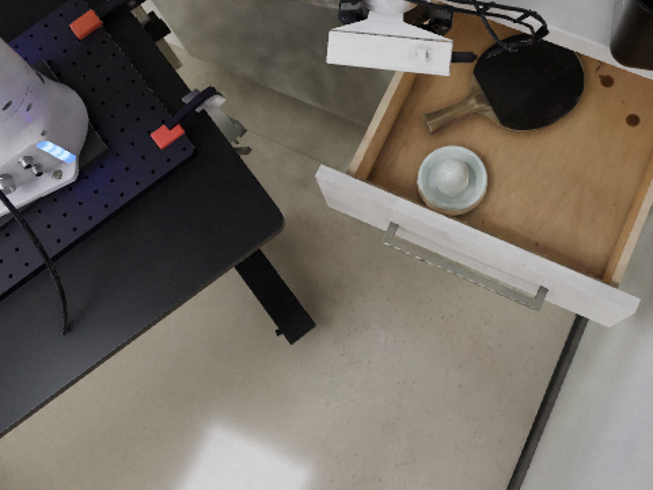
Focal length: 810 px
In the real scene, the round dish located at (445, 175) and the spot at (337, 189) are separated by one hundred fifty-eight millimetres, point to point.
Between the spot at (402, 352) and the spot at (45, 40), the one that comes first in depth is the spot at (45, 40).
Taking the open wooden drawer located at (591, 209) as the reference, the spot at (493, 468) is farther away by six hundred millimetres.
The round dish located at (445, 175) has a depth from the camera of one thousand one hundred twenty-nine millimetres.
